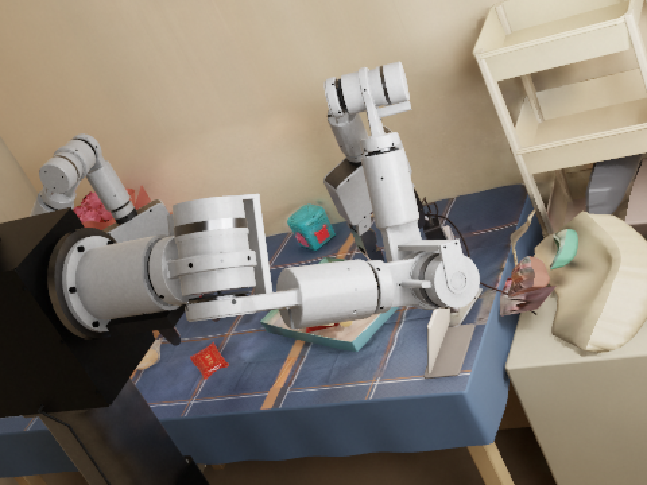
1. Along the viewing direction, how far away is the mint-green curved container @ x=570, y=240?
[A] 1.96 meters
[B] 0.97 meters
[A] 1.96 meters
2. Give me the depth of the red patterned snack pack @ x=201, y=360.
[A] 6.07 meters
[B] 3.71 meters
[C] 2.26 meters
[D] 9.94 meters
[C] 2.26 meters
3. ok so the point at x=291, y=478 and the teal decorated box @ x=316, y=236, which one is further away from the camera in this shot
[A] the teal decorated box @ x=316, y=236
[B] the point at x=291, y=478
[B] the point at x=291, y=478
